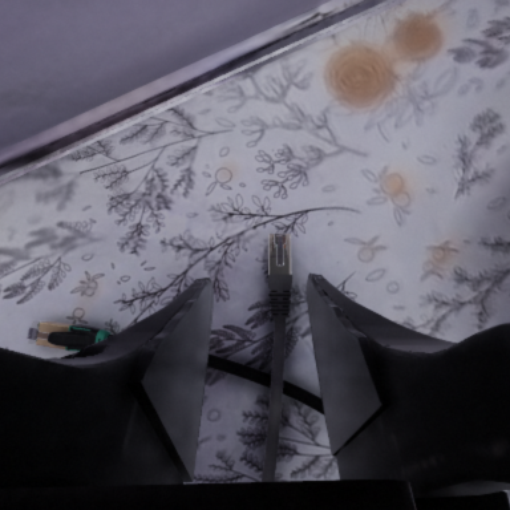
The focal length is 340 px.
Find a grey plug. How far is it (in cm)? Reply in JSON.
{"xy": [276, 266], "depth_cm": 17.8}
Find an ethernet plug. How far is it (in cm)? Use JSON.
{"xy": [80, 332], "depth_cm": 17.3}
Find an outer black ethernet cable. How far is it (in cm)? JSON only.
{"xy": [256, 375], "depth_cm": 17.5}
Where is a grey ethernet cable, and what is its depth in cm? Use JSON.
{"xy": [270, 468], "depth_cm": 16.1}
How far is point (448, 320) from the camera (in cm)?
18.4
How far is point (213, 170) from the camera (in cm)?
19.1
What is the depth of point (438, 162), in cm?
19.2
